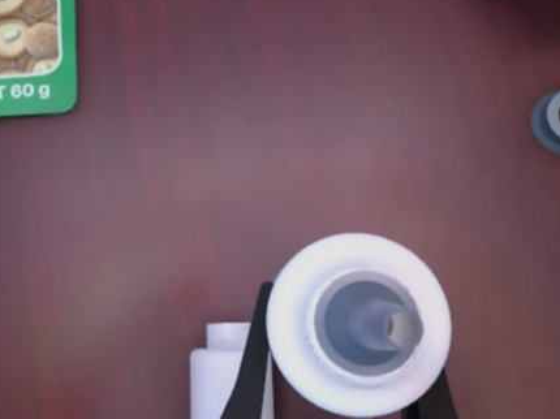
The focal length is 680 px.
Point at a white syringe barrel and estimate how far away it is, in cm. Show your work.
Position in the image: (314, 378)
Opposite edges: (266, 325), (450, 325)
Apparent span = 450 − 266 = 184 px
Actual span ≈ 4.3 cm
Depth = focal length × actual span / apparent span = 680 × 4.3 / 184 = 15.9 cm
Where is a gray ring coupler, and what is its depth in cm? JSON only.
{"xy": [547, 111], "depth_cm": 37.8}
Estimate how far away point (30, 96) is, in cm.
42.6
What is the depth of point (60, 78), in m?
0.427
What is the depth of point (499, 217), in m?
0.385
